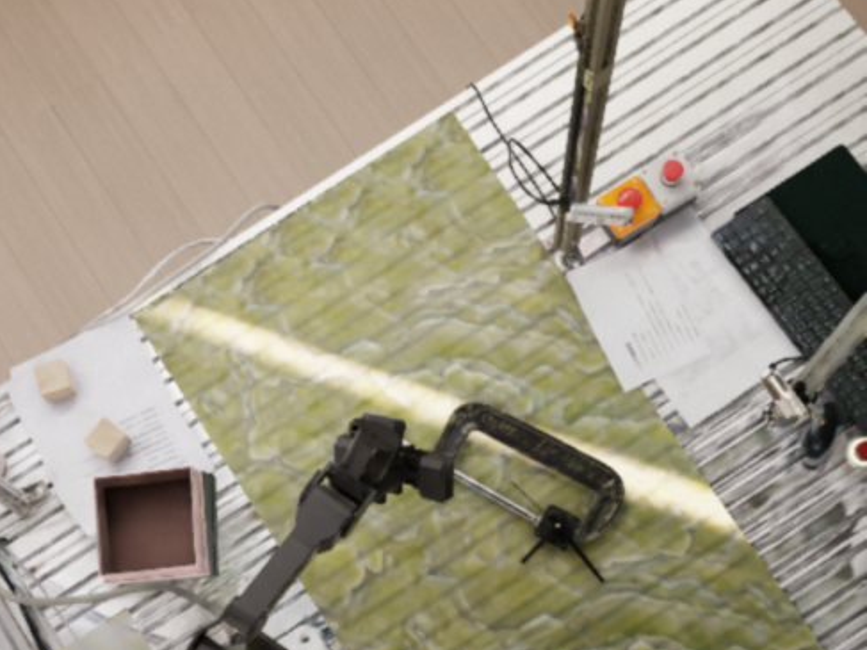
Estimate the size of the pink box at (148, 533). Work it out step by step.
Real size ≈ 15.5 cm
Opposite edges: (144, 470), (152, 576)
Size in the image = √((152 − 144)² + (576 − 470)²) = 106 px
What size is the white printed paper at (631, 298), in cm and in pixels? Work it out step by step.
Real size ≈ 20.6 cm
Opposite edges: (609, 254), (667, 371)
Size in the image = √((667 − 609)² + (371 − 254)²) = 131 px
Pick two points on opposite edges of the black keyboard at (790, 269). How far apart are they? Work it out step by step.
Real size ≈ 11.0 cm
Opposite edges: (756, 296), (812, 253)
Size in the image = √((812 − 756)² + (296 − 253)²) = 71 px
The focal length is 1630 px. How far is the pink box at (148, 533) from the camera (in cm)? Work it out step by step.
Distance = focal length × real size / size in the image = 1630 × 15.5 / 106 = 238.3 cm
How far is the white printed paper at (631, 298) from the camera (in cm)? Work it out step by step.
Distance = focal length × real size / size in the image = 1630 × 20.6 / 131 = 256.3 cm
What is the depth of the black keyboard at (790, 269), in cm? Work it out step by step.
Distance = focal length × real size / size in the image = 1630 × 11.0 / 71 = 252.5 cm
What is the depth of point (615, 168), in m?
2.591
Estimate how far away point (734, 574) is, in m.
2.446
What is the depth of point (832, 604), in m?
2.425
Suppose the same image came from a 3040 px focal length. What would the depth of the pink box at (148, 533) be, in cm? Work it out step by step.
Distance = focal length × real size / size in the image = 3040 × 15.5 / 106 = 444.5 cm
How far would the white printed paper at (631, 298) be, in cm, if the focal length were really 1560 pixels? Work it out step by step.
Distance = focal length × real size / size in the image = 1560 × 20.6 / 131 = 245.3 cm
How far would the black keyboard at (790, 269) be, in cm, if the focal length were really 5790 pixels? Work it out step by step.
Distance = focal length × real size / size in the image = 5790 × 11.0 / 71 = 897.0 cm
